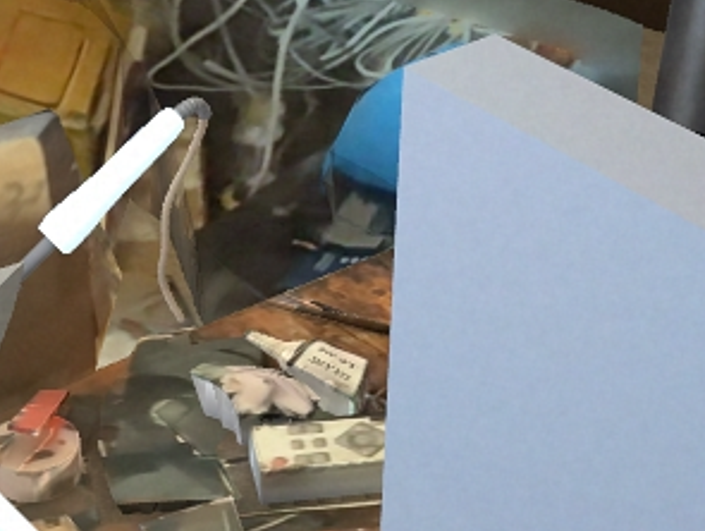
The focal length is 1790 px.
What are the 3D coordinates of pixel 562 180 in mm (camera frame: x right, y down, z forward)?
(46, -19, 397)

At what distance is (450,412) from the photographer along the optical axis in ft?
1.509

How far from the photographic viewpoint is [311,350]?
3.487 ft

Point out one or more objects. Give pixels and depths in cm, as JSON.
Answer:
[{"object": "glue container", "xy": [321, 364], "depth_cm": 105.4}, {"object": "remote control", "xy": [359, 448], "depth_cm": 98.7}, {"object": "white tapered cylinder", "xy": [60, 230], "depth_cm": 92.1}]

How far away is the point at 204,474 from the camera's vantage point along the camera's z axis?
992 mm

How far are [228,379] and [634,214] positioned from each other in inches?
25.84

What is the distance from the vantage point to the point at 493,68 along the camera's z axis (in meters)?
0.428

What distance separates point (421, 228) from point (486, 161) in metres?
0.034

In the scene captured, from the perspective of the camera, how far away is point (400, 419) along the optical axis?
0.479 meters

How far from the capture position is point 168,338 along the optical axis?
3.648ft

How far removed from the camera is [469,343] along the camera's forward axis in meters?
0.444

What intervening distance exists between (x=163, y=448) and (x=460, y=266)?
59.7 cm

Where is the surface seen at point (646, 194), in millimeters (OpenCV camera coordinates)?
(62, -15, 380)

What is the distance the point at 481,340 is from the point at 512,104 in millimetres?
62

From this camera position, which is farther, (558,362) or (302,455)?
(302,455)

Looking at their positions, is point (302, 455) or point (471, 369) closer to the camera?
point (471, 369)

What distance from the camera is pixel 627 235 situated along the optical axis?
387 mm
